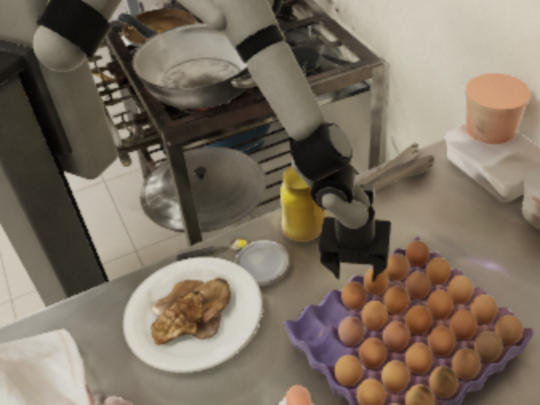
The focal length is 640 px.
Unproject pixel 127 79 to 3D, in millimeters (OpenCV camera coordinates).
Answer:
(-419, -365, 1915)

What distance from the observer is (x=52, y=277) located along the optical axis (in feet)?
4.34

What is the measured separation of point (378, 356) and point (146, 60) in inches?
45.34

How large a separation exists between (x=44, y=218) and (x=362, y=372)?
66.4 cm

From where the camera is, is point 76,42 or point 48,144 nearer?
point 76,42

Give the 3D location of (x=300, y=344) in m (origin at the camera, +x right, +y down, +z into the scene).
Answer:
(0.048, 0.224, 1.000)

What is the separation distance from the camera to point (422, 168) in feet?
4.27

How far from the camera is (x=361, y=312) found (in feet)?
3.39

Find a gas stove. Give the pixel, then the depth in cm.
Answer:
(132, 143), 166.2 cm

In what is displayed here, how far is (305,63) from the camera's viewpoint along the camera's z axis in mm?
1800

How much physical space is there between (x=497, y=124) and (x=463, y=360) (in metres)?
0.52

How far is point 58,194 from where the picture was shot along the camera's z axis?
4.079 feet

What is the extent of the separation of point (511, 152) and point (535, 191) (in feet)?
0.44

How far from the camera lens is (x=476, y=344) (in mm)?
944

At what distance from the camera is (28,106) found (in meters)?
1.12

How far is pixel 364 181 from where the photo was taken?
51.26 inches

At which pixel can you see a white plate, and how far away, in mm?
(241, 320), 1080 mm

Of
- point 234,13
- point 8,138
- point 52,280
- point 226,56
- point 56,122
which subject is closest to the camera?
point 234,13

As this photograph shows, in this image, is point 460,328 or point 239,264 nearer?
point 460,328
